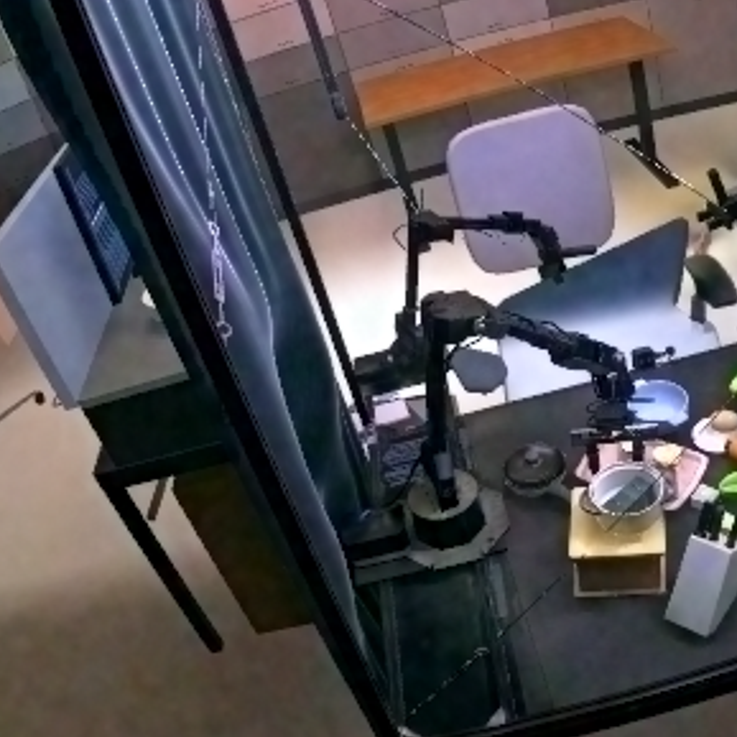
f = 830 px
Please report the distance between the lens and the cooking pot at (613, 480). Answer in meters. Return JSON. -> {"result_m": 1.28}
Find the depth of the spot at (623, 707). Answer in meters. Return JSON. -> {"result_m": 1.10}
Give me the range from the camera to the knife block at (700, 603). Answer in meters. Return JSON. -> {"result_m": 1.13}
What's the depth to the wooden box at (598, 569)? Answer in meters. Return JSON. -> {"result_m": 1.24}
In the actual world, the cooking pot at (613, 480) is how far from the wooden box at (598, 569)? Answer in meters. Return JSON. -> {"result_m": 0.14}
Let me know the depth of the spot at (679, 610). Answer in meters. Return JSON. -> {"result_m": 1.16}
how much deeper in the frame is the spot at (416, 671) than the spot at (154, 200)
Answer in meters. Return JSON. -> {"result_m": 0.62}
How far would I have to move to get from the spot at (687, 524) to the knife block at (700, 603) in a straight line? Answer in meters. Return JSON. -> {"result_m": 0.22}
